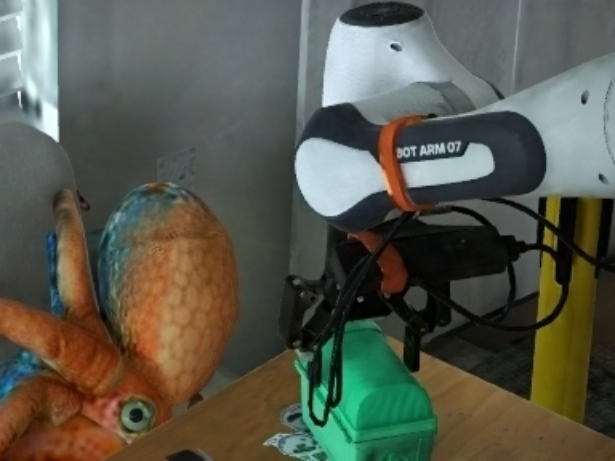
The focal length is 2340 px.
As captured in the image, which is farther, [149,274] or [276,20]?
[276,20]

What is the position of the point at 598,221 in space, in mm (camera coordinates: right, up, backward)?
(308, 9, -2492)

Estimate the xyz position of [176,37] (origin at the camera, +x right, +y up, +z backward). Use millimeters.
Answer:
(-185, 274, -3325)

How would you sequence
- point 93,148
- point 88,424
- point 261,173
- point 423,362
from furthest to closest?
point 261,173 > point 93,148 > point 88,424 > point 423,362

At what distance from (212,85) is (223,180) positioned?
0.546ft

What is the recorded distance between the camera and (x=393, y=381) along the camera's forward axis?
6.510 ft

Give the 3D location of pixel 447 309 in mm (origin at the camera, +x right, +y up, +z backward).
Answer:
(121, -68, -2019)

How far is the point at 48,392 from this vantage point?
9.083 feet

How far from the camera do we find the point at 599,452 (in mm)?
2088

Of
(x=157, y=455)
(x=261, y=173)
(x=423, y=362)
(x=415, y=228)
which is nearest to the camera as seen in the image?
(x=415, y=228)

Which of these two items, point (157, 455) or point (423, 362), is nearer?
point (157, 455)

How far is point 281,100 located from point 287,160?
11.0 centimetres

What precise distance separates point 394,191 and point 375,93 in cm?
16.0

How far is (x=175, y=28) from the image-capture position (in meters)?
3.315

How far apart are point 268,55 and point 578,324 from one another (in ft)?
3.450

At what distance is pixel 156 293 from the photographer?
9.261 feet

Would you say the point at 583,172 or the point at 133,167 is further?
the point at 133,167

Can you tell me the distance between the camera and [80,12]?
318.3 centimetres

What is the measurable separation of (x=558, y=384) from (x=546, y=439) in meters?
0.480

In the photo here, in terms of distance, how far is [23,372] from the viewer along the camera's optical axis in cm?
278.4

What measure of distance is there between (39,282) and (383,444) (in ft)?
3.613

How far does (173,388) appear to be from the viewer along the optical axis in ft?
9.284

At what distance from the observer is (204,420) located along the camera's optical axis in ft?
6.907
